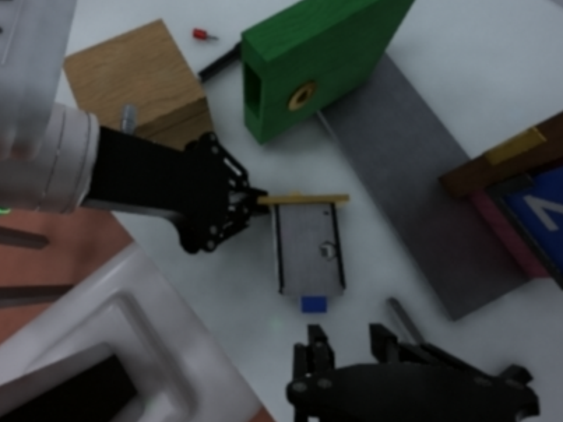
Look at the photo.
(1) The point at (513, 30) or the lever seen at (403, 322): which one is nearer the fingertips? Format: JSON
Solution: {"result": "lever seen at (403, 322)"}
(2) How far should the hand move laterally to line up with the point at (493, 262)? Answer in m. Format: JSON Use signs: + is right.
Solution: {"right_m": 0.154}
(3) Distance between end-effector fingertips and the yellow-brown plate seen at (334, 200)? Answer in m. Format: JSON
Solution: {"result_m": 0.104}
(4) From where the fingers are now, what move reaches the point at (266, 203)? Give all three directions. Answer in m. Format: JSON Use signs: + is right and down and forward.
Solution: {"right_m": -0.045, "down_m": -0.087, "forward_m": 0.051}
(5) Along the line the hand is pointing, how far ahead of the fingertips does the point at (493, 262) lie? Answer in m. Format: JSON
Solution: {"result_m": 0.071}
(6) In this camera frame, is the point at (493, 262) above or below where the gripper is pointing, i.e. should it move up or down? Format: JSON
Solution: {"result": "up"}
